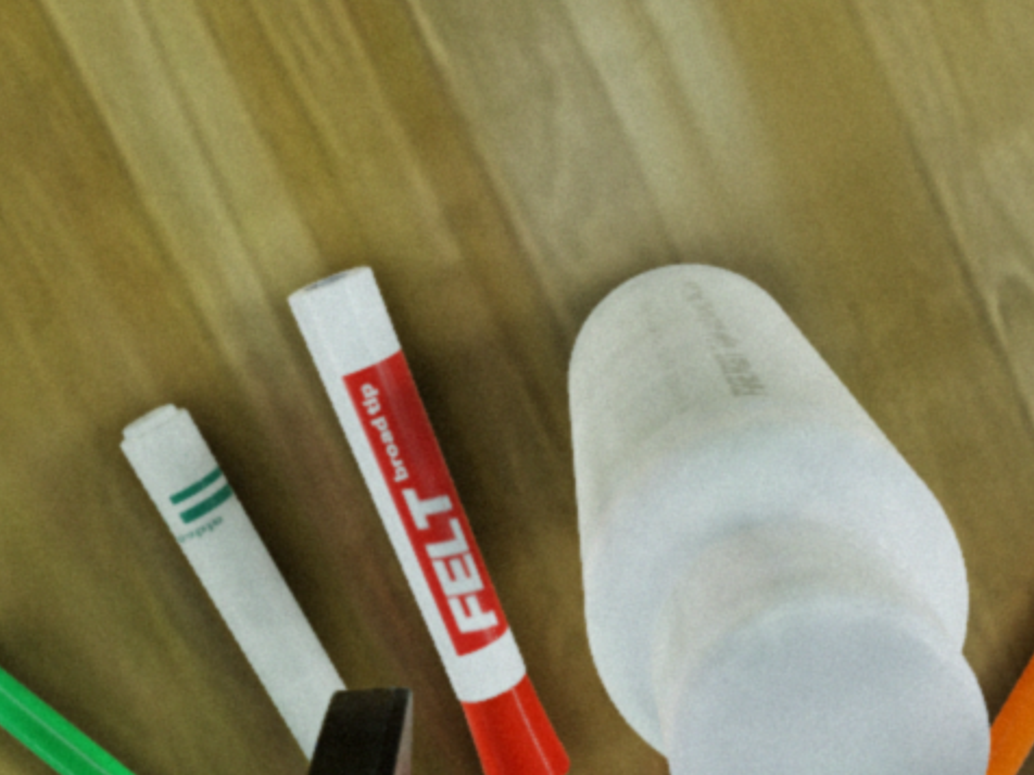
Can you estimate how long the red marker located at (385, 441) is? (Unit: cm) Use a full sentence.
The estimated length of the red marker located at (385, 441) is 9.3 centimetres.
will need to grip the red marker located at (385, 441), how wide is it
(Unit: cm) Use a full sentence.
The span of the red marker located at (385, 441) from edge to edge is 1.6 centimetres.
